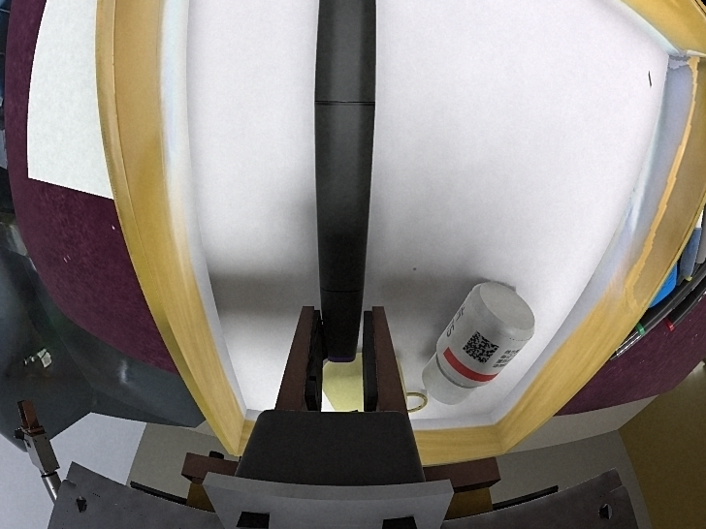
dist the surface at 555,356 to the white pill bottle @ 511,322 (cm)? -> 9.0cm
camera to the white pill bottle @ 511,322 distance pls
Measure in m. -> 0.114m
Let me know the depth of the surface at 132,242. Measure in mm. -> 78mm
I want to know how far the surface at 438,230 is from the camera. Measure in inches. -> 4.9in
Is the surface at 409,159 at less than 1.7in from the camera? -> No
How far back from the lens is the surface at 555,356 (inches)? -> 6.4in
